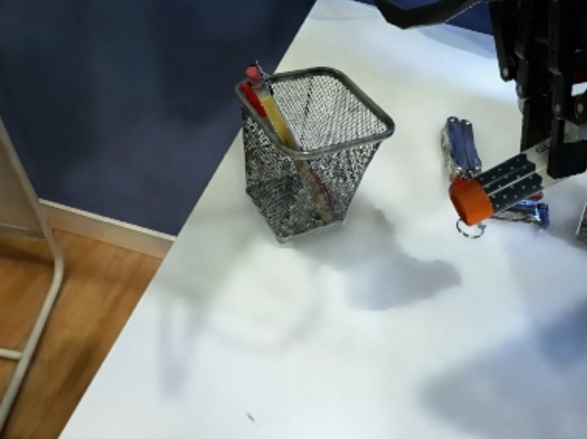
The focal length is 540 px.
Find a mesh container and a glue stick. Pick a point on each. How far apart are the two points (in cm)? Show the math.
Mesh container: pixel (284, 236), depth ≈ 44.8 cm
Glue stick: pixel (521, 177), depth ≈ 32.1 cm
Gap in the image plane ≈ 14.7 cm
Depth gap = 44.8 - 32.1 = 12.7 cm
Straight-line distance = √(gap in the image plane² + depth gap²) = √(14.7² + 12.7²) = 19.4 cm
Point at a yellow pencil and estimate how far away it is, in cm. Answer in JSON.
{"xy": [258, 89], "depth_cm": 32.5}
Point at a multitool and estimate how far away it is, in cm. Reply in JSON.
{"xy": [452, 146], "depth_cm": 55.6}
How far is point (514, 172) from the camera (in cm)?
32.2
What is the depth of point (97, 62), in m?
1.02
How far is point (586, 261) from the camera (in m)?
0.49
